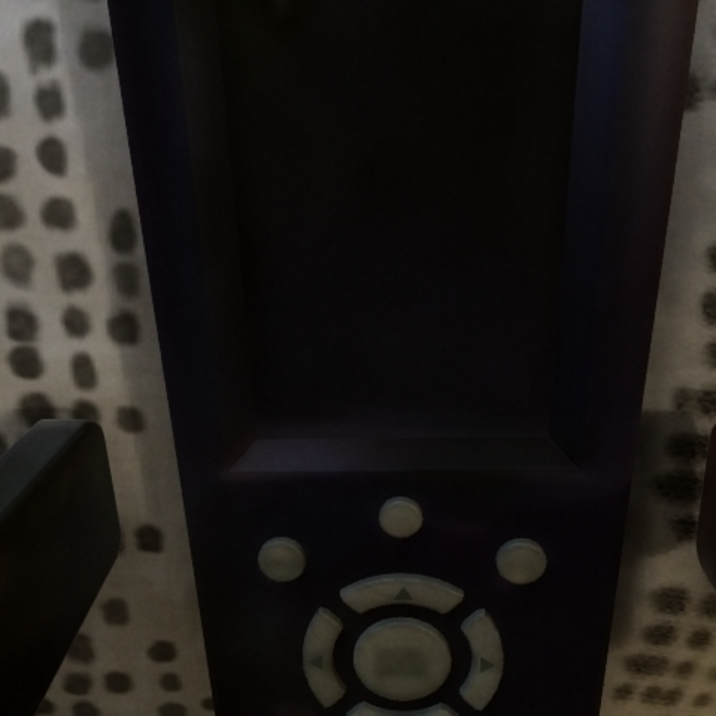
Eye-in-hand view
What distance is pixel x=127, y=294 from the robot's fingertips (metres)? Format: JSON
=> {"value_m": 0.046}
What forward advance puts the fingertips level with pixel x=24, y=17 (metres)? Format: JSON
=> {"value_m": 0.012}
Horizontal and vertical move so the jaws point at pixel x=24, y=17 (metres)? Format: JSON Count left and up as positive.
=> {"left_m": 0.051, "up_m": 0.057}
